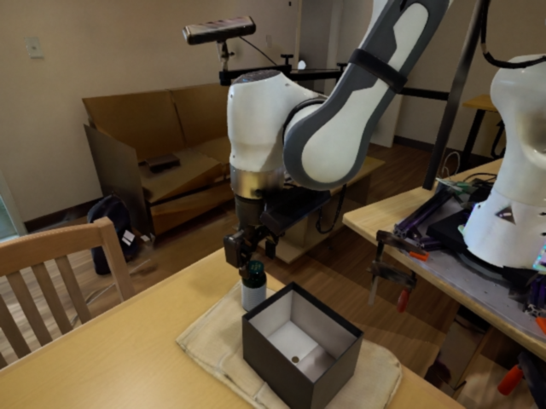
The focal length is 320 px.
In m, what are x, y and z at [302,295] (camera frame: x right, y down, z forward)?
(0.053, 0.163, 0.566)

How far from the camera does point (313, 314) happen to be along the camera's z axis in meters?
0.561

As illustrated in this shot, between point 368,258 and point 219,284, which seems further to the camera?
point 368,258

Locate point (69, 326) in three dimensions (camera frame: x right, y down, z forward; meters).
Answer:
(-0.508, 0.306, 0.789)

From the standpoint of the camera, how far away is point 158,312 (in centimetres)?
65.1

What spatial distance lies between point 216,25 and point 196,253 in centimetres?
152.8

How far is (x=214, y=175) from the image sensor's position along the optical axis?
7.394 ft

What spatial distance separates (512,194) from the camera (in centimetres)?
60.3

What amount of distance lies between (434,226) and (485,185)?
13.59 inches

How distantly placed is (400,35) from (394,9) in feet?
0.082

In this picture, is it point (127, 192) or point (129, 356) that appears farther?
point (127, 192)

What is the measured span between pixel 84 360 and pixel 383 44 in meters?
0.666

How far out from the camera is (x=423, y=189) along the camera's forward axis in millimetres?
1072

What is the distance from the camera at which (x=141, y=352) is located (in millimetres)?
571

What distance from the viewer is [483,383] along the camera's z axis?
133.2 centimetres

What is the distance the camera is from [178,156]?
241.8 cm

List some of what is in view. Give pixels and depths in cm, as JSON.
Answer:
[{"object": "black box", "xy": [316, 362], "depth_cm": 54.9}, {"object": "chair", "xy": [28, 247], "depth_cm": 68.5}]

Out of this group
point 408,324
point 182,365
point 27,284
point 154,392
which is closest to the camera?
point 154,392
